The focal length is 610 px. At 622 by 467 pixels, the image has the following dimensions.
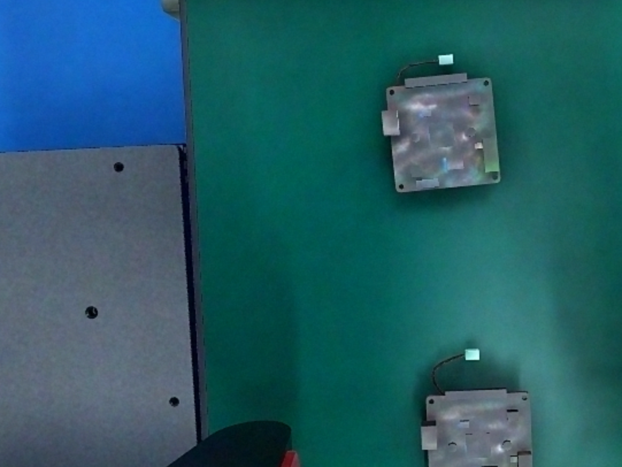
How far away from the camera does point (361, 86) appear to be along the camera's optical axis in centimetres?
23.2

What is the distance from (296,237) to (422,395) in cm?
7.9

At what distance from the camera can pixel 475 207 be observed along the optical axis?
0.742 ft

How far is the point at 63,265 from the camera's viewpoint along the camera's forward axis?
2.208 feet

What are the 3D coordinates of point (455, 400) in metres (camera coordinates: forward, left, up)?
(0.218, -0.054, -0.061)

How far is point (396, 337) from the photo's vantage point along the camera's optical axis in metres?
0.237

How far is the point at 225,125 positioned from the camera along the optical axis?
24.5 cm

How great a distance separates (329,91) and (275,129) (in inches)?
1.00

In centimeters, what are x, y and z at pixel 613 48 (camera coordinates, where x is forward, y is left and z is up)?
(21.0, -11.6, 7.1)

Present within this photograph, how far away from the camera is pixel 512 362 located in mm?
228

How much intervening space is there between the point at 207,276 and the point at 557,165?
14.2 centimetres

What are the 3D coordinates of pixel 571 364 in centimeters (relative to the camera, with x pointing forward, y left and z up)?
(22.3, -10.2, -5.1)

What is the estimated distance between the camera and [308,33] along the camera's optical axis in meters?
0.235

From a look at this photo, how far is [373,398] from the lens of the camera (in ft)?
0.791

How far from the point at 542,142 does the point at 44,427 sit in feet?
2.053

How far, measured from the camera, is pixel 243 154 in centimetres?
24.4

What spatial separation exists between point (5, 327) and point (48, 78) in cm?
55.4
